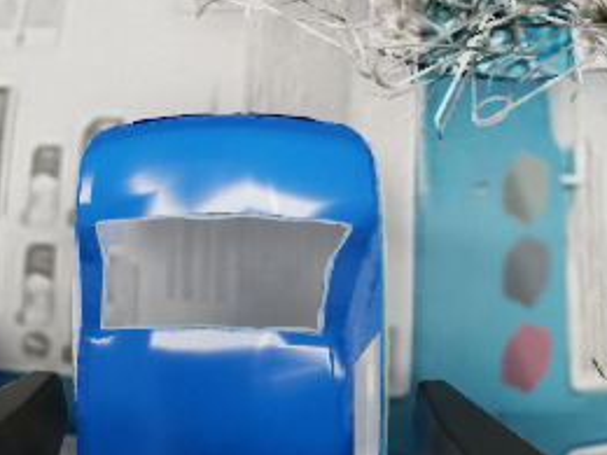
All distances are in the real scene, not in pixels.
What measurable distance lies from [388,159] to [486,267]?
1.06 inches

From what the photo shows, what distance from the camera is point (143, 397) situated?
69 mm

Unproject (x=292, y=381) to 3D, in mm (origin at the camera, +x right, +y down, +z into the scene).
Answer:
(-1, 18, 70)

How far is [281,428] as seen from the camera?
0.069 meters

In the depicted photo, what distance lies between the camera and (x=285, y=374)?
0.070 meters

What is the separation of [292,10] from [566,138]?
0.059 meters

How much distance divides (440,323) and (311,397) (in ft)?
0.146

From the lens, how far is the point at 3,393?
80 millimetres

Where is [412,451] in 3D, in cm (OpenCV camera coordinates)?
(2.0, 4.2, 10.6)

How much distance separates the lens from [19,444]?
0.076m

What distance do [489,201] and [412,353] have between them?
0.103 ft

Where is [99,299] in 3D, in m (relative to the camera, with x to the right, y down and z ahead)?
(-0.026, 0.010, 0.074)

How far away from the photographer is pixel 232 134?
0.082 meters

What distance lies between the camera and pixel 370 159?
8.3 cm

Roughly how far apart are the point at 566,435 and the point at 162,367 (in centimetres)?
8.0

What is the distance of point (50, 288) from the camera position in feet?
0.360

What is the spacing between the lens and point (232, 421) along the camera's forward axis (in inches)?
2.71
